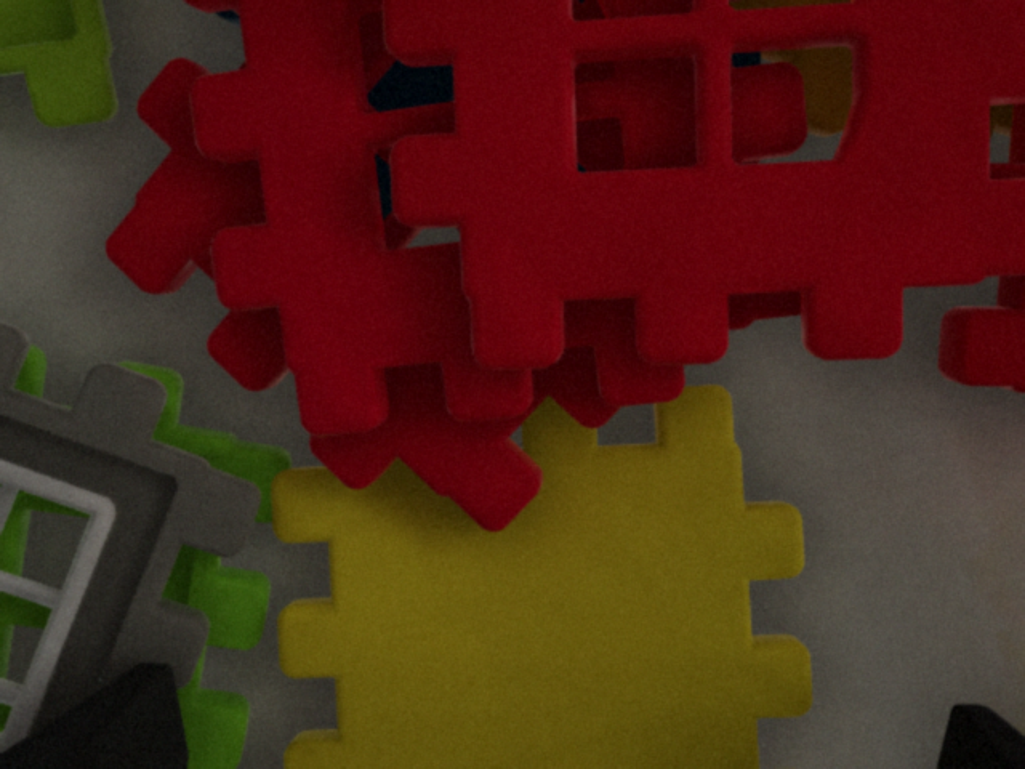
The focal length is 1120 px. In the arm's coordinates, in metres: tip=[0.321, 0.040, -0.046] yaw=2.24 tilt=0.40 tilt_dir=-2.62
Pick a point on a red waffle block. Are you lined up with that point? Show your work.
Red waffle block: at (900, 135)
Where the gripper would land: (550, 704)
Gap right in the picture ≈ 0.027 m
Gap up in the picture ≈ 0.057 m
Picture right, in the arm's axes = (cos(yaw), sin(yaw)) = (cos(2.24), sin(2.24)) = (-0.620, 0.784)
Picture up, in the arm's axes = (-sin(yaw), cos(yaw)) = (-0.784, -0.620)
Move = gap right × picture right + gap up × picture up = 0.027 × (-0.620, 0.784) + 0.057 × (-0.784, -0.620) = (-0.061, -0.014) m
Target = tip + move = (0.321, 0.040) + (-0.061, -0.014) = (0.260, 0.026) m
Length of the move = √((-0.061)² + (-0.014)²) = 0.063 m
Lined up (within 0.02 m)? 0.063 ≥ 0.02, so no
